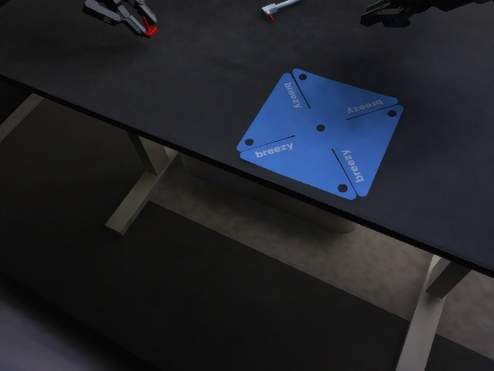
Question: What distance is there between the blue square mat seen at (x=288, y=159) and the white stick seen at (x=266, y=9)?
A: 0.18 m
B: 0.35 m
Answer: B: 0.35 m

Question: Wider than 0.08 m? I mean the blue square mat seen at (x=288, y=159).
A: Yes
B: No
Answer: A: Yes

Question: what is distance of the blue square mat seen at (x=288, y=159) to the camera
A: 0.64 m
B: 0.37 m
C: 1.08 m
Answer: A: 0.64 m

